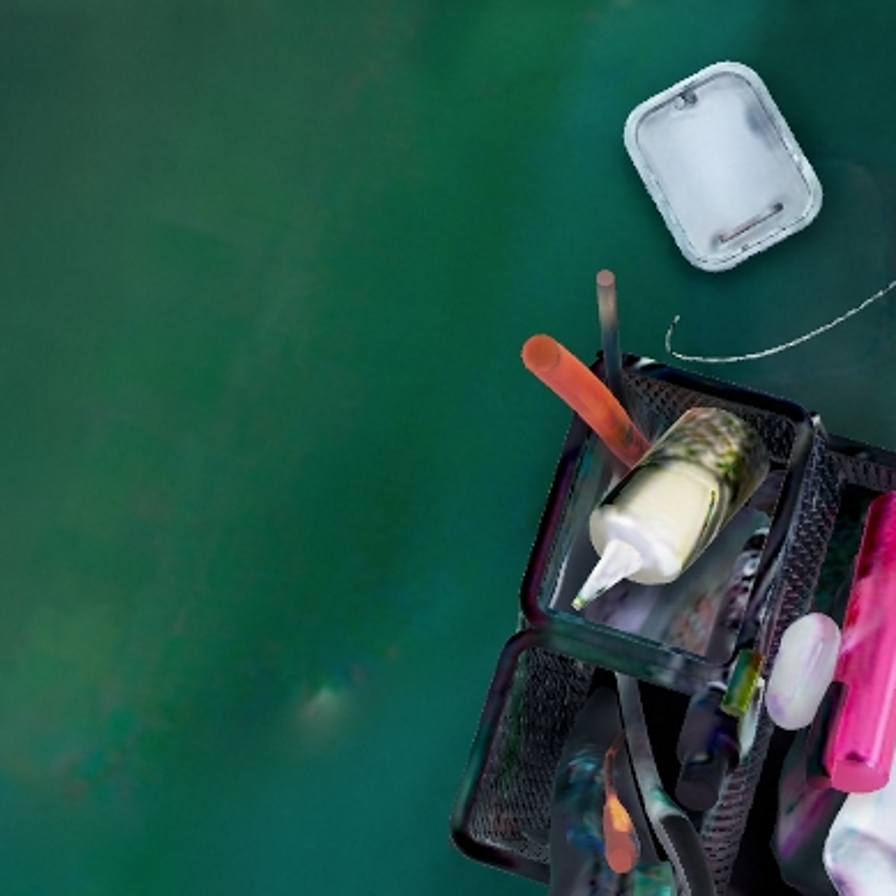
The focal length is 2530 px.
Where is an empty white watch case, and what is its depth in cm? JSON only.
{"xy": [735, 146], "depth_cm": 58.7}
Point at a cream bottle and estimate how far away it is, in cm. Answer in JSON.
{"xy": [717, 473], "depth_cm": 49.6}
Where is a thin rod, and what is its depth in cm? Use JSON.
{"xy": [611, 302], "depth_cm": 45.2}
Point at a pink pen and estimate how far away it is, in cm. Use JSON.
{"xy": [878, 629], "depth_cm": 52.0}
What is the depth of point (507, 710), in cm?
49.3
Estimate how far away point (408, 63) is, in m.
0.605
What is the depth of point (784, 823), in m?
0.545
